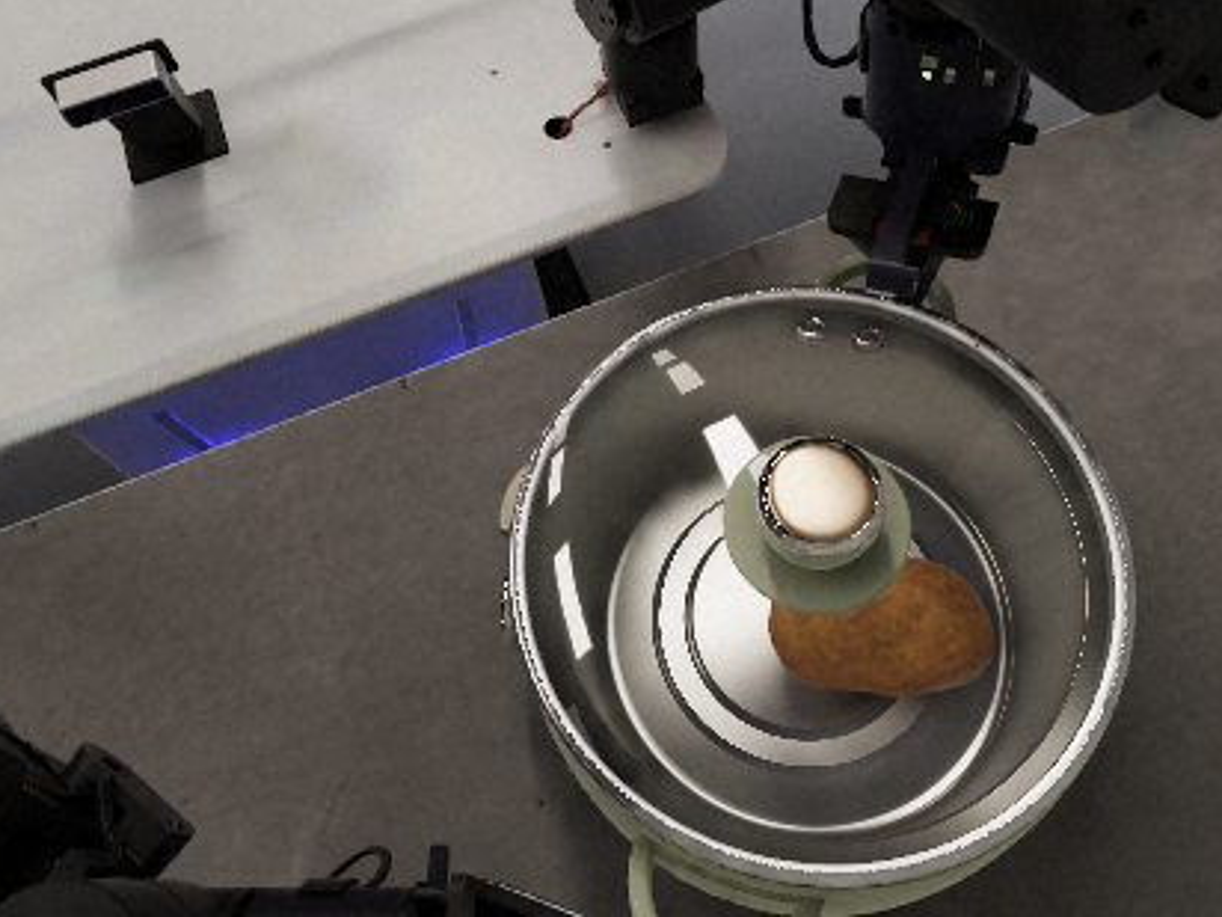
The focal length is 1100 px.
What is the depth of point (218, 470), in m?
0.622
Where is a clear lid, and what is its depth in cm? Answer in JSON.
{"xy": [817, 580], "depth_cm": 39.1}
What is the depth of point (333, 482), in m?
0.613
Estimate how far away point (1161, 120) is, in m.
0.365
